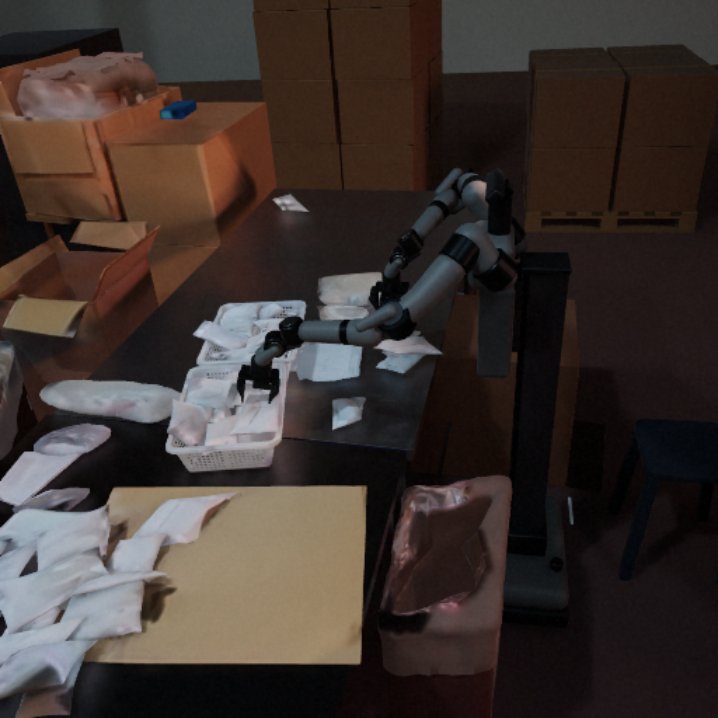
Prompt: Need depth of the white plastic basket at pixel (264, 445) from the camera. Measure in m.
Response: 1.85 m

Prompt: Estimate the camera's range to the plastic lined box at pixel (443, 673). Measure in m.
Response: 1.69 m

Prompt: How far is the plastic lined box at pixel (443, 673) to the white plastic basket at pixel (264, 445) in m?
Response: 0.70 m

Prompt: The surface at (199, 558) closer than 3 m to the lens?
Response: Yes

Prompt: At what distance from the camera does the flat brown cardboard sheet at pixel (246, 596) appear in m?
Response: 1.57 m

Prompt: How far is the white packet at pixel (178, 523) located from the flat brown cardboard sheet at pixel (246, 596) in m?
Response: 0.28 m

Prompt: Of the white packet at pixel (178, 523) and the surface at (136, 446), which is a longer way from the camera?
Response: The surface at (136, 446)

